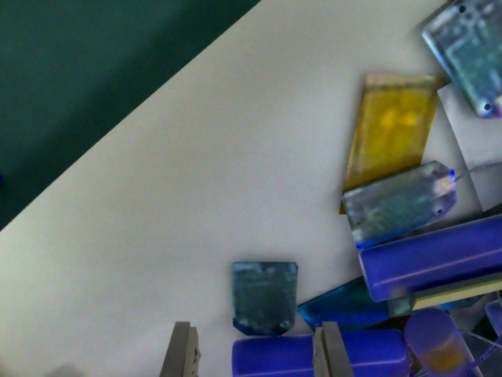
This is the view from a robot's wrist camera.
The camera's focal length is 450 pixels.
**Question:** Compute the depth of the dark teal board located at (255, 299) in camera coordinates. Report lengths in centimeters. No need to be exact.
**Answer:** 17 cm.

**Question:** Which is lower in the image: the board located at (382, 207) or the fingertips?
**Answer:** The fingertips.

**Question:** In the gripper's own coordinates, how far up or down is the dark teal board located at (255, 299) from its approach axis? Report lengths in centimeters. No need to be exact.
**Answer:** Down by 1 cm.

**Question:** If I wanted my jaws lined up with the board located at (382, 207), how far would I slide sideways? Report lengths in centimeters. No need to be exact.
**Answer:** Right by 4 cm.

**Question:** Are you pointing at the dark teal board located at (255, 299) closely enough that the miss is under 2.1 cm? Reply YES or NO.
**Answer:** YES.

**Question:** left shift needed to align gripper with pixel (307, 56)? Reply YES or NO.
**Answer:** NO.

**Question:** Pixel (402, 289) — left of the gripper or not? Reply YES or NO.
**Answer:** NO.

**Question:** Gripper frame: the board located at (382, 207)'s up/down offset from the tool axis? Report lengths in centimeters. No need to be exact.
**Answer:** Up by 3 cm.

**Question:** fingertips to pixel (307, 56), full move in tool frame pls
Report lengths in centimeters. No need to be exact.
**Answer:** Right by 1 cm, up by 8 cm, forward by 3 cm.

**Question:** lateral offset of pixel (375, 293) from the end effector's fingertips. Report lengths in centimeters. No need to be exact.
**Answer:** Right by 4 cm.

